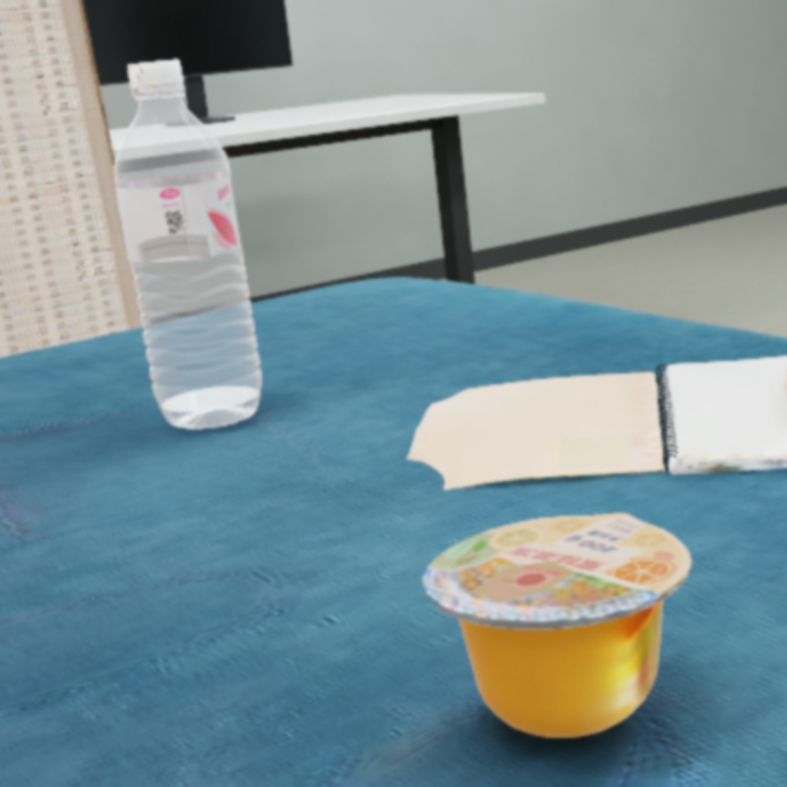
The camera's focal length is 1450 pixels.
### Looking at the picture, what's the actual width of the orange jelly cup (m)?
0.083

### Looking at the picture, what's the actual width of the clear water bottle at pixel (224, 378) (m)?
0.068

### What's the camera depth reading for the spiral notebook (m)?
0.825

### The clear water bottle at pixel (224, 378) — how long is it (m)?
0.206

### depth of the clear water bottle at pixel (224, 378)
(Unit: m)
0.903

